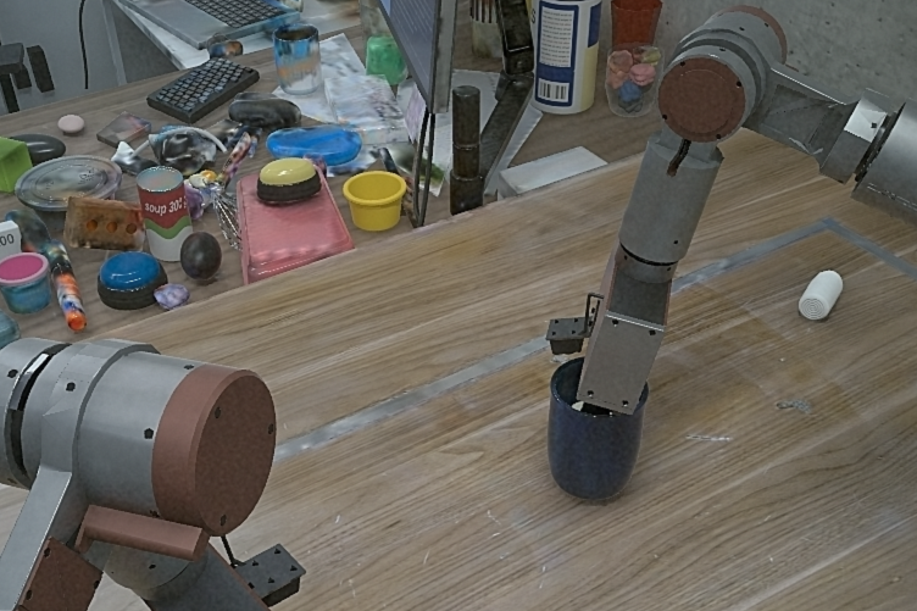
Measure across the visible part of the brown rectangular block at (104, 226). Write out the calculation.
Actual size ≈ 6.4 cm
Edge pixels: (103, 249), (107, 200)
Apparent size = √((107 - 103)² + (249 - 200)²) = 49 px
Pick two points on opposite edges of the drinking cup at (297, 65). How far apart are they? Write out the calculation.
Actual size ≈ 11.6 cm
Edge pixels: (294, 24), (300, 94)
Apparent size = √((300 - 294)² + (94 - 24)²) = 70 px
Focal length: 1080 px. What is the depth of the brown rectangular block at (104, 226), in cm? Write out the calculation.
Depth = focal length · actual size / apparent size = 1080 · 6.4 / 49 = 141.1 cm
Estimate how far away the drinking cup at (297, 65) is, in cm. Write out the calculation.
Depth = focal length · actual size / apparent size = 1080 · 11.6 / 70 = 179.0 cm
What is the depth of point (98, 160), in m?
1.543
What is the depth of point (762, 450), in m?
0.988
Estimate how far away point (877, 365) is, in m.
1.077
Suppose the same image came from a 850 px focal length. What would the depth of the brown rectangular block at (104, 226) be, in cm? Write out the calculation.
Depth = focal length · actual size / apparent size = 850 · 6.4 / 49 = 111.0 cm
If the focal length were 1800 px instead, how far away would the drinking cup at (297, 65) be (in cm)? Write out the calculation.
Depth = focal length · actual size / apparent size = 1800 · 11.6 / 70 = 298.3 cm
